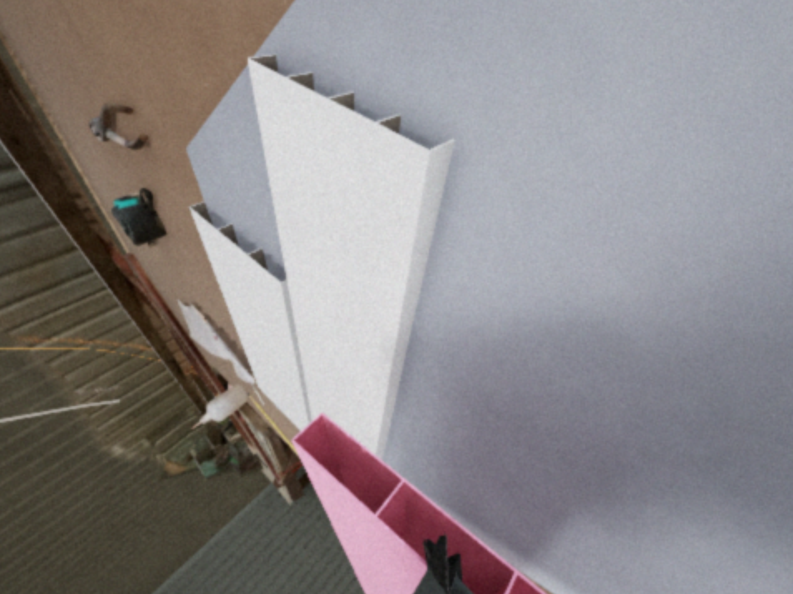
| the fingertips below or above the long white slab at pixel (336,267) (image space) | Below. |
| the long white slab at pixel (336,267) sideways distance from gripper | Left 5 centimetres. |
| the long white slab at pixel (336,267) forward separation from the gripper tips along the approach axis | 12 centimetres. |
